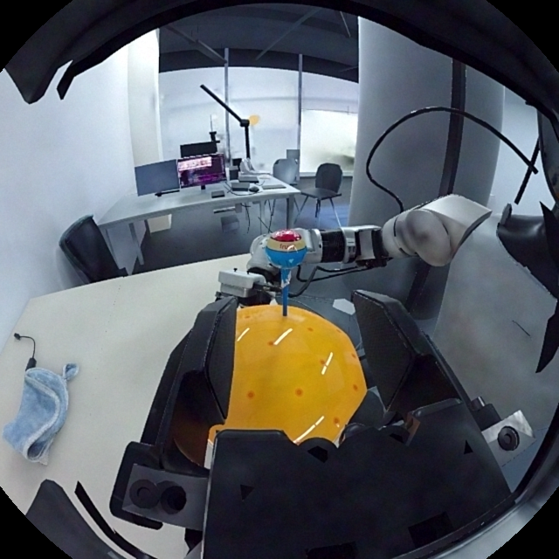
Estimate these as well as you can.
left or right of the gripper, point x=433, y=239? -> right
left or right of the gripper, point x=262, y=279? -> left
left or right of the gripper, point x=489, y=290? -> right
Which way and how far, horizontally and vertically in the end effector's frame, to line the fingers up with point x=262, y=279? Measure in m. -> left 0.023 m, down 0.106 m
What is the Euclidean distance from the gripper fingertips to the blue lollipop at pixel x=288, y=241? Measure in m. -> 0.045 m
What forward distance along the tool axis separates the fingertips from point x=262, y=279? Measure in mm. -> 211 mm
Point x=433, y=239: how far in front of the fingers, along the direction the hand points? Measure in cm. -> 11.4 cm
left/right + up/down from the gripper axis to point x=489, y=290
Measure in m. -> right 0.172 m, down 0.021 m
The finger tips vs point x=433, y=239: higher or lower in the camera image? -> lower
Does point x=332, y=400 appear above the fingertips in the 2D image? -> no
